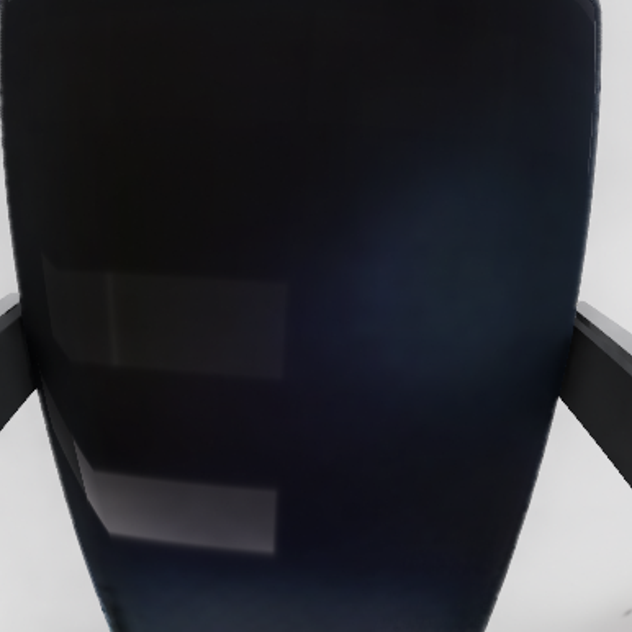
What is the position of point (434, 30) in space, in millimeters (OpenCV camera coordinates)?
(14, -34, 57)

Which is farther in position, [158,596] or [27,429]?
[27,429]

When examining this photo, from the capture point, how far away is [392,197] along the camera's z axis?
6.4 cm

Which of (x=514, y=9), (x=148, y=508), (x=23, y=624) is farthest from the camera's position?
(x=23, y=624)

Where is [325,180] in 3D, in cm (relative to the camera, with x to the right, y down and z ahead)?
(0.1, -1.6, 6.3)

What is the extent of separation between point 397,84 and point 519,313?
0.03 meters

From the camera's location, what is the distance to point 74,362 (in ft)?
0.23

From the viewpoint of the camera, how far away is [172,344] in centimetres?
7.0

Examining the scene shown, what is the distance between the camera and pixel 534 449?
78 millimetres

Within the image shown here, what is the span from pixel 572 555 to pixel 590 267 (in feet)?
0.32

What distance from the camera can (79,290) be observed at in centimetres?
6.7

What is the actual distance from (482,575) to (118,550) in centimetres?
6.6

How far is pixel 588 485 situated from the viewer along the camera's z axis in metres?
0.14

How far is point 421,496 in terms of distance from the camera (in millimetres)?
81

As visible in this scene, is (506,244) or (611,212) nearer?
(506,244)

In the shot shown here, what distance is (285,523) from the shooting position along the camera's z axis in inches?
3.22
